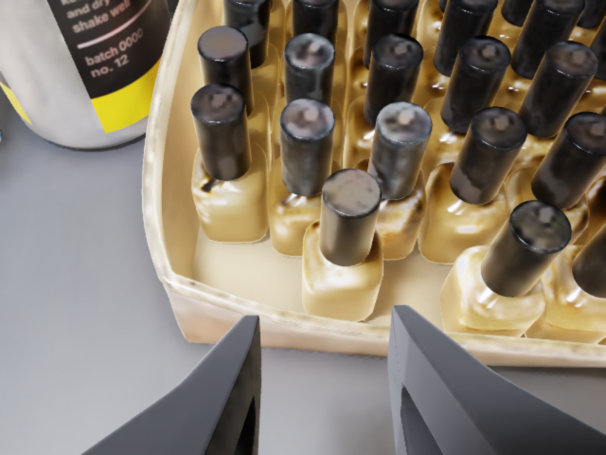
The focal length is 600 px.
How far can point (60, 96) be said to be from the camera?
214mm

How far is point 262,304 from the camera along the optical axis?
0.17 m

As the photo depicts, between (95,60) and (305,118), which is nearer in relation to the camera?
(305,118)

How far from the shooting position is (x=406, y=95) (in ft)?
0.62

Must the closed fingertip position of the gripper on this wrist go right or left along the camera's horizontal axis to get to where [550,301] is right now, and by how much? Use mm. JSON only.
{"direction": "right", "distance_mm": 71}

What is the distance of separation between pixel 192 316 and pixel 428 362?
0.12 metres

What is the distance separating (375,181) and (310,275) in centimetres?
3.9

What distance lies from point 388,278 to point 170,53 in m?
0.11

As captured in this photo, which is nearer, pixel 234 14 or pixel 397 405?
pixel 397 405

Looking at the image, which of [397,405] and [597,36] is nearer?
[397,405]

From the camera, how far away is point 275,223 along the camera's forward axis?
19.9cm

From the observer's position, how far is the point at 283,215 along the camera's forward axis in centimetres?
19.3

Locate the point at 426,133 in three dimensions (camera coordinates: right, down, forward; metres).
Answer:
(0.034, -0.026, 0.166)

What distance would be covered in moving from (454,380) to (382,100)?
0.13 m

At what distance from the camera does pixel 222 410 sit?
69 mm

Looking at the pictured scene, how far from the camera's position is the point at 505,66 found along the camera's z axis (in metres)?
0.18

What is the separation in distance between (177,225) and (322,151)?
6.1 centimetres

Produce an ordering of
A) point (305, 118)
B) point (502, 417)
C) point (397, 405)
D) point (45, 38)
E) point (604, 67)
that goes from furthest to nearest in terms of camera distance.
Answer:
point (604, 67) → point (45, 38) → point (305, 118) → point (397, 405) → point (502, 417)

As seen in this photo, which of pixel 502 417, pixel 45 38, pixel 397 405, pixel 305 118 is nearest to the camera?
pixel 502 417

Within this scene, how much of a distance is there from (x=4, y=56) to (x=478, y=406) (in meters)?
0.20

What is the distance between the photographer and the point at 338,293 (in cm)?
18.3

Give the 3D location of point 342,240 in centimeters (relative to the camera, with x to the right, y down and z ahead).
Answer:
(1.1, 0.3, 16.4)

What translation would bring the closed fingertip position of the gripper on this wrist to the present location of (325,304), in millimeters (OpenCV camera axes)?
(3, 4, 80)

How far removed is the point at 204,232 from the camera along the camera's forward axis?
218 millimetres

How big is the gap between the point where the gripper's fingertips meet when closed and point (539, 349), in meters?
0.09

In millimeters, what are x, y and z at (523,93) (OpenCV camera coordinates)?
(79, -48, 216)

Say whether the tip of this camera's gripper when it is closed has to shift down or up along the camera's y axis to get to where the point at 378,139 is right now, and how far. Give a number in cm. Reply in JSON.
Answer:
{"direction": "up", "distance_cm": 4.5}
